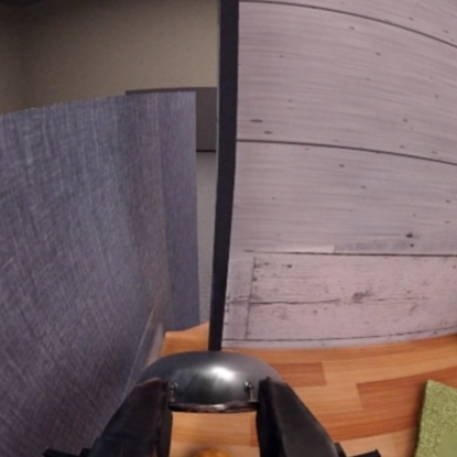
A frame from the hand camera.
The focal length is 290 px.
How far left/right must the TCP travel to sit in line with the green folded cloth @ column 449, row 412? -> About 22.4 centimeters to the right, I think.
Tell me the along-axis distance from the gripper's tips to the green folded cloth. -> I'd say 6.1 centimeters.
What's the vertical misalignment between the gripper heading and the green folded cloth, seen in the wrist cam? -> A correction of 11.5 centimeters down.
